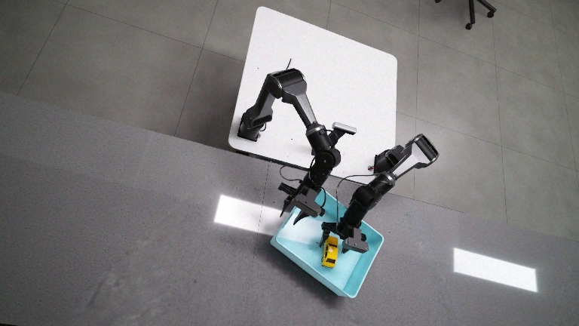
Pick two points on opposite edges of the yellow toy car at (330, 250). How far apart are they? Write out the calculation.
Actual span ≈ 10.7 cm
Endpoints: (327, 267), (333, 236)
Span in pixels = √((333 − 327)² + (267 − 236)²) = 32 px
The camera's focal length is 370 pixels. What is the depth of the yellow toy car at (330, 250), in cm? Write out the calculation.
Depth = focal length × actual span ÷ span in pixels = 370 × 10.7 ÷ 32 = 123.7 cm
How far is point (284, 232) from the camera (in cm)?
126.8
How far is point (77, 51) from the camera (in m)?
2.11
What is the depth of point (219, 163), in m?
1.28
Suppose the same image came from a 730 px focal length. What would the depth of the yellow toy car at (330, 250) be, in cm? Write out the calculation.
Depth = focal length × actual span ÷ span in pixels = 730 × 10.7 ÷ 32 = 244.1 cm
